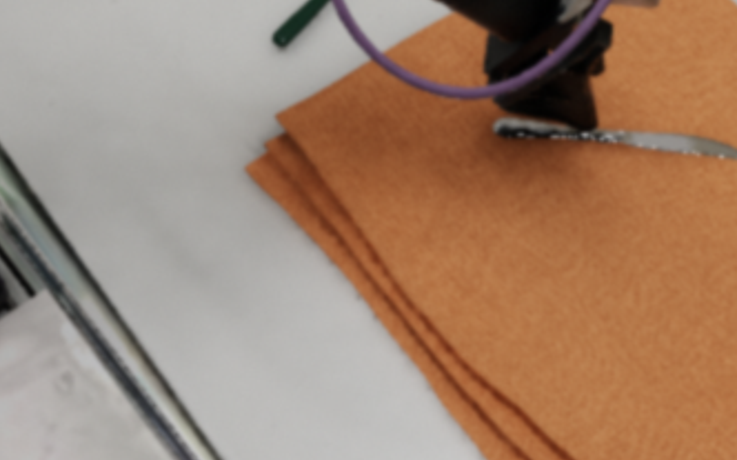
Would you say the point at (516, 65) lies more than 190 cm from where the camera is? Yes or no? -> no
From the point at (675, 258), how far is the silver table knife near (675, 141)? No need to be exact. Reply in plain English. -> Best guess: 10 cm.
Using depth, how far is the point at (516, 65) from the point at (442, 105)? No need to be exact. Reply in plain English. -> Just about 14 cm.
